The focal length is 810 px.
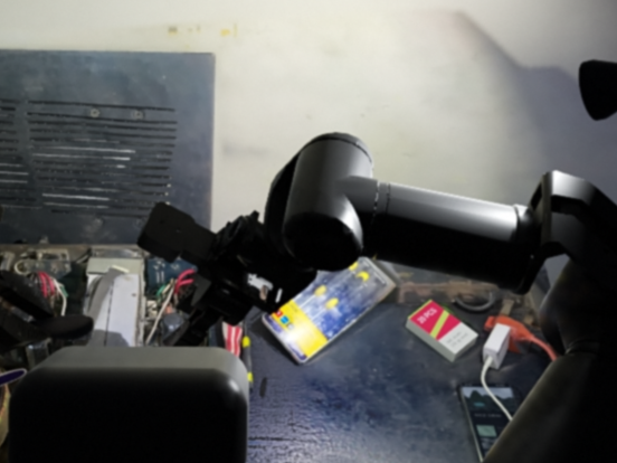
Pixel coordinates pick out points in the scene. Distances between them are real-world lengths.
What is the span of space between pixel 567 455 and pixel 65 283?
0.89 metres

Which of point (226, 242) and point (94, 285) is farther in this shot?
point (94, 285)

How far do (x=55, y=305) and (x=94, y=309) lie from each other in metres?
0.11

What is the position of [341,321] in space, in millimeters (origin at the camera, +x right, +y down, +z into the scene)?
(49, 136, 1274)

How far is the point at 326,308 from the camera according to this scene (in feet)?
4.20

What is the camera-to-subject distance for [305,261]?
764 mm

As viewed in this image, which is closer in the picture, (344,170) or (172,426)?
(172,426)

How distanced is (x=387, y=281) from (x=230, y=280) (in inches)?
18.57

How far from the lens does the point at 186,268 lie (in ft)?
4.22

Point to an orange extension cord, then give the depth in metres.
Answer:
(519, 334), 1.287 metres

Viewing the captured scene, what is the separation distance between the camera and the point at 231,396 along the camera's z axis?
503mm

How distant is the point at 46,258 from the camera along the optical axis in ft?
4.20

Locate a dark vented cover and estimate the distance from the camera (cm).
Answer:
[18,77], 121.5 cm

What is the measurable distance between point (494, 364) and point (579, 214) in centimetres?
57.7

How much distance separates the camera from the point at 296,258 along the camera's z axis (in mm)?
778

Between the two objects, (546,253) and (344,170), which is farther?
(344,170)

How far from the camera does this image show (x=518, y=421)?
2.183ft

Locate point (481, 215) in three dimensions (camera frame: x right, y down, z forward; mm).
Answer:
(156, -16, 758)

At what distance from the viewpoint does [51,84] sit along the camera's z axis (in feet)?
4.02
